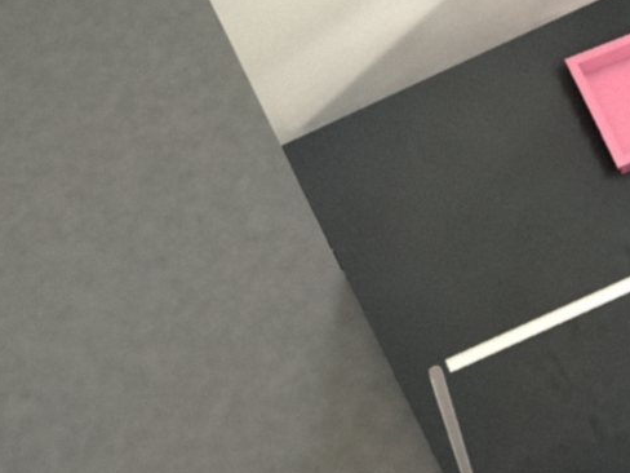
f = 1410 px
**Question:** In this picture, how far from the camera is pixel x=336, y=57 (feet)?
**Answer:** 10.0 feet.

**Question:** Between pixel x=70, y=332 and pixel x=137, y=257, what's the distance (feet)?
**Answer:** 0.9 feet.

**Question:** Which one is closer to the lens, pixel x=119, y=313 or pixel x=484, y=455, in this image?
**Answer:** Pixel x=484, y=455.

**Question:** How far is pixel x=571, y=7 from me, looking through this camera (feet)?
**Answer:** 10.6 feet.

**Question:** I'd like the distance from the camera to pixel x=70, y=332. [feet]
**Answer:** 13.1 feet.

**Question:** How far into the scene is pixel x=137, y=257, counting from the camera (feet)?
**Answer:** 13.2 feet.

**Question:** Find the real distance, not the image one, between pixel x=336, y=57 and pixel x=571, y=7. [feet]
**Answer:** 1.9 feet.

